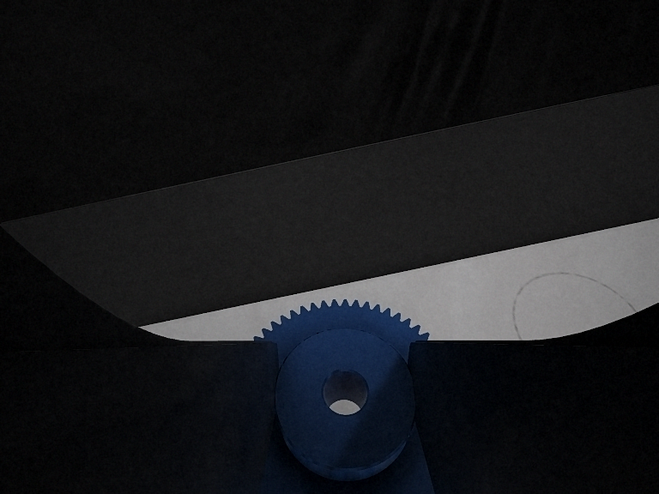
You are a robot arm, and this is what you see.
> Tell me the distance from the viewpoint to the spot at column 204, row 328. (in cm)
21.2 centimeters
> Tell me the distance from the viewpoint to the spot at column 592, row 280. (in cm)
22.4 centimeters
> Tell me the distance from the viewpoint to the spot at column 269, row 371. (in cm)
9.2 centimeters
